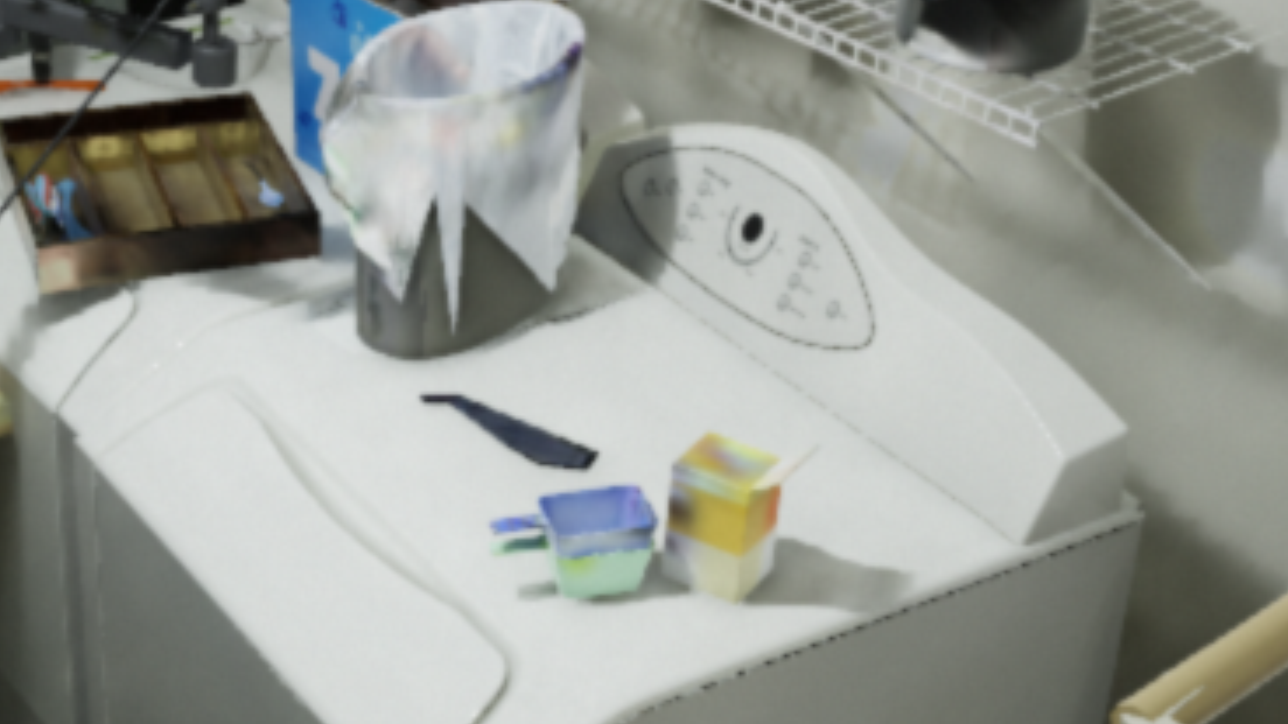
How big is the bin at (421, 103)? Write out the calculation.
Physical span ≈ 33.6 cm
Edge pixels: (451, 6), (451, 355)
Span in pixels = 355 − 6 = 349 px
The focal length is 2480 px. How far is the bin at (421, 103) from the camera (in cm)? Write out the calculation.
Distance from the camera = focal length × physical span / span in pixels = 2480 × 33.6 / 349 = 238.8 cm
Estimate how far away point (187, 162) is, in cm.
269.6
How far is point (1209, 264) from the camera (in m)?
2.420
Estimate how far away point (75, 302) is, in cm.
251.4
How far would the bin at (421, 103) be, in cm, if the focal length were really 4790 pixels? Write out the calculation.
Distance from the camera = focal length × physical span / span in pixels = 4790 × 33.6 / 349 = 461.2 cm
